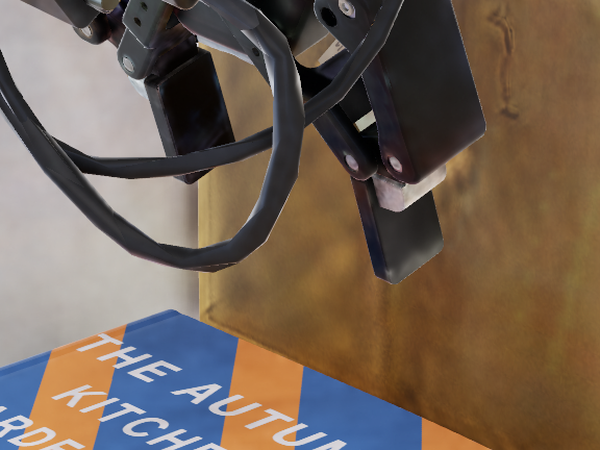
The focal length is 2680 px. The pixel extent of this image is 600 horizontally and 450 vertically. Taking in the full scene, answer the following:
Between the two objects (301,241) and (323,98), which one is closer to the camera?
(323,98)

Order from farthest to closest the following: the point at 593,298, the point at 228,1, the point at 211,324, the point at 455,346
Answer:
1. the point at 211,324
2. the point at 455,346
3. the point at 593,298
4. the point at 228,1

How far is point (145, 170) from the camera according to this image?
613 mm

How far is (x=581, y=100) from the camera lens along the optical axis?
75.5cm

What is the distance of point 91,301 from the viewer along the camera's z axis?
0.91 metres

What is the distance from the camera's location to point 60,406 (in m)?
0.79

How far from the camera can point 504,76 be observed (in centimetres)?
77.9

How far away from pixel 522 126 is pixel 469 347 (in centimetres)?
8.1

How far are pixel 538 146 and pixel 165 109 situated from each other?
11.1cm

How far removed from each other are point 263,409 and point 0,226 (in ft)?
0.43

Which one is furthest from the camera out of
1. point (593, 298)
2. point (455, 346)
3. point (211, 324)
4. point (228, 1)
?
point (211, 324)

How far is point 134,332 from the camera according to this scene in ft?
2.77

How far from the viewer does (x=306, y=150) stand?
86.2 cm

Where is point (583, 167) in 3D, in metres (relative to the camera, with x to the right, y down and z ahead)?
(0.081, -0.016, 0.762)

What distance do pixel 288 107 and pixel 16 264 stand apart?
32.7cm

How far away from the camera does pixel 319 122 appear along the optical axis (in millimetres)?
721

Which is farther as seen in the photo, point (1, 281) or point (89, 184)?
point (1, 281)

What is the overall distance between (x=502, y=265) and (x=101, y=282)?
0.17 m

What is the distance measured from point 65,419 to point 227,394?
0.163 ft

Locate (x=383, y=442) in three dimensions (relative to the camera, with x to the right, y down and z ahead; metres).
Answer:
(0.024, 0.062, 0.766)

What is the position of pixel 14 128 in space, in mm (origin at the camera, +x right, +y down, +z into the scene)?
(-65, -22, 613)

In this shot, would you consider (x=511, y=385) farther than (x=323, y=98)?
Yes

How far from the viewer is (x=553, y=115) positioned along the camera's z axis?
2.514 ft
